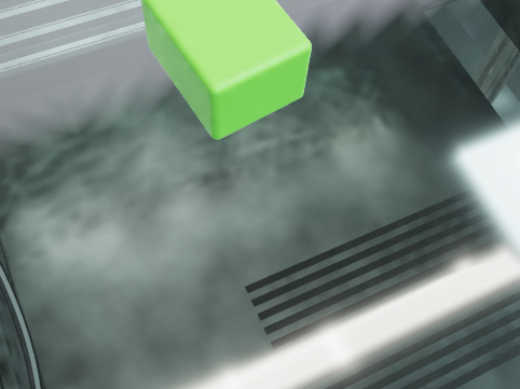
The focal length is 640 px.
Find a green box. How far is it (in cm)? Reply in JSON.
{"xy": [223, 71], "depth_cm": 23.3}
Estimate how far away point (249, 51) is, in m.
0.238
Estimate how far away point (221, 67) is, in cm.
23.3
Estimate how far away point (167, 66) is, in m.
0.264
